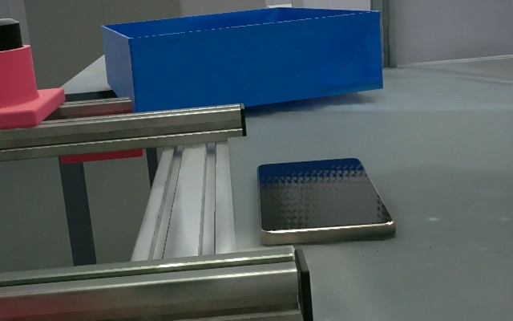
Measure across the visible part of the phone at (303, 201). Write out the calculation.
Real span ≈ 7.6 cm
Edge pixels: (258, 204), (380, 196)
Span in the image = √((380 − 258)² + (204 − 196)²) = 122 px
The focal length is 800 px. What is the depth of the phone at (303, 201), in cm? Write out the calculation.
Depth = focal length × real span / span in the image = 800 × 7.6 / 122 = 49.8 cm
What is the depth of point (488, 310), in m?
0.346
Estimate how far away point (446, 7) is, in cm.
113.8
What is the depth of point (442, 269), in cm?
39.6
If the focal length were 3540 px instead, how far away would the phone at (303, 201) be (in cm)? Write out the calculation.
Depth = focal length × real span / span in the image = 3540 × 7.6 / 122 = 220.5 cm
